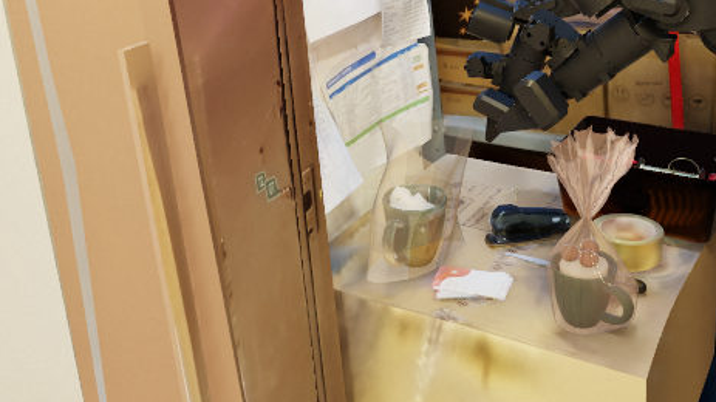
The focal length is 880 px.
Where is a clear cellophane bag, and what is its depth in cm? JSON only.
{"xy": [419, 190], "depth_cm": 112.6}
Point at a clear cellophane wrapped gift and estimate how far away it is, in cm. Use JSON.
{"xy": [588, 254], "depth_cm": 109.5}
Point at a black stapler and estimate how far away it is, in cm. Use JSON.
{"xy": [506, 220], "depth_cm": 134.5}
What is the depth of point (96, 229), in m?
0.958
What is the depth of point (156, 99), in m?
0.864
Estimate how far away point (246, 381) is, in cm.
99.5
